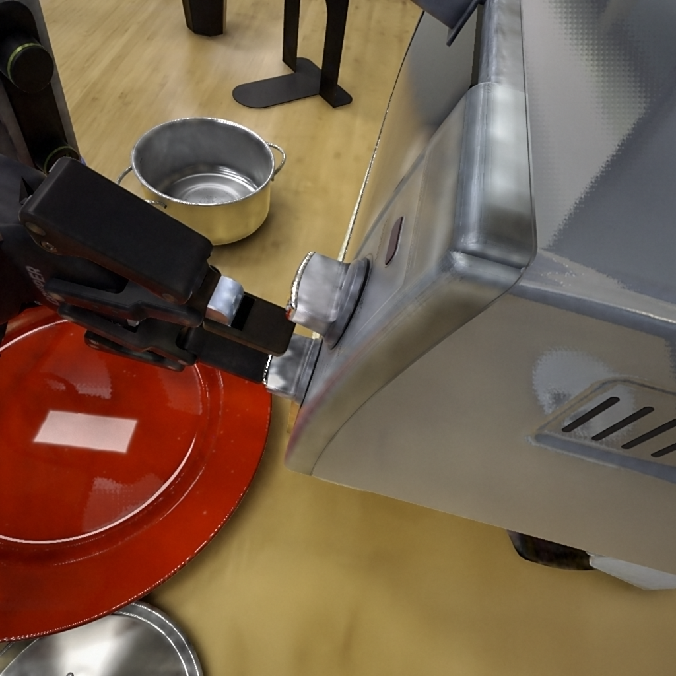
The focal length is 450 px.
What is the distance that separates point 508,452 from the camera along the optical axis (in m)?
0.163

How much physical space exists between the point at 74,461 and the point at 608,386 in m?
0.302

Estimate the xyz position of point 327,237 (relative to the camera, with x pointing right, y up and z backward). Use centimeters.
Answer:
(-1.0, 9.9, -43.8)

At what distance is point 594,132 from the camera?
5.16 inches

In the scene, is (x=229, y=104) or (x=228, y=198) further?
(x=229, y=104)

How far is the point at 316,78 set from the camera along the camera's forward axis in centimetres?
59.1

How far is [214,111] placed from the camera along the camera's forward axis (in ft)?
1.706

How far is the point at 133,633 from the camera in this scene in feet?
0.804

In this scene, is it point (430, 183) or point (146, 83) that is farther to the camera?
point (146, 83)

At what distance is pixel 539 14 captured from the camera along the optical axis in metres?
0.178

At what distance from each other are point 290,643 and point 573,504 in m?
0.179

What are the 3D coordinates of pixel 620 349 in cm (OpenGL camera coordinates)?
(6.8, -0.3, -10.7)

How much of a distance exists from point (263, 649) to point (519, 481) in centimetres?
18.1

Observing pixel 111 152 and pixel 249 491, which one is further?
pixel 111 152

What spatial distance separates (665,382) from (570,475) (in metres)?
0.068

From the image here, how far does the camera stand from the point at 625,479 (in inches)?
6.31

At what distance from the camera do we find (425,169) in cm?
14.4
